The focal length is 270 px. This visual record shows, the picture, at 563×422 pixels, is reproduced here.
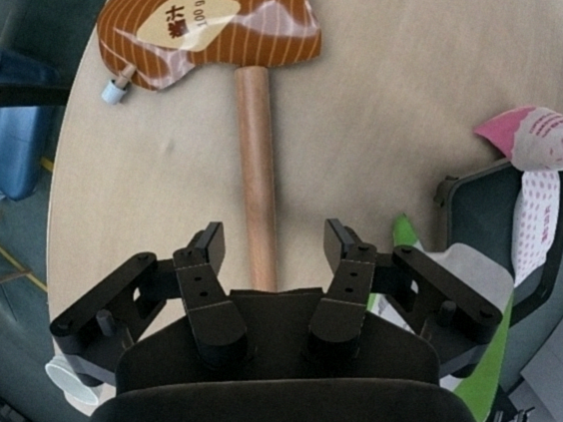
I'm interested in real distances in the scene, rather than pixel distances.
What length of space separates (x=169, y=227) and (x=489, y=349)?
26.7cm

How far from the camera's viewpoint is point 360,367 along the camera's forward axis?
0.05 meters

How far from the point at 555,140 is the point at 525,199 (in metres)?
0.14

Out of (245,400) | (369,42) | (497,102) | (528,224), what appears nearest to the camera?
(245,400)

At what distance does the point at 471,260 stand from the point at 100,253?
33.4 centimetres

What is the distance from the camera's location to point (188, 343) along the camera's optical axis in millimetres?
60

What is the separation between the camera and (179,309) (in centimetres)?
26.7

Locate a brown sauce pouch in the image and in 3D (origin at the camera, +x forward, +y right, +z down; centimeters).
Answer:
(166, 42), at (16.6, -9.1, -13.2)

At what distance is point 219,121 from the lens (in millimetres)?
204

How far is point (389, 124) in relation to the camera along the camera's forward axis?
0.21 m

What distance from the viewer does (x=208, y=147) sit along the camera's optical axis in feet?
0.69

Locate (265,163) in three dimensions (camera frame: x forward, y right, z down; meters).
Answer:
(0.195, -0.012, -0.036)

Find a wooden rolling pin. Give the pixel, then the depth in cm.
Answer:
[250,153], 19.1 cm

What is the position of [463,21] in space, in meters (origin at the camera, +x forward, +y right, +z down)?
(0.178, 0.194, -0.185)

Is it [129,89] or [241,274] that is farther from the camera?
[241,274]

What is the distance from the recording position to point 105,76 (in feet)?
0.59

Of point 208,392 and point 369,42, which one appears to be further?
point 369,42

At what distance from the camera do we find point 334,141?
21.5cm

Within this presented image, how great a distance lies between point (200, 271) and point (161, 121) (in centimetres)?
16.8
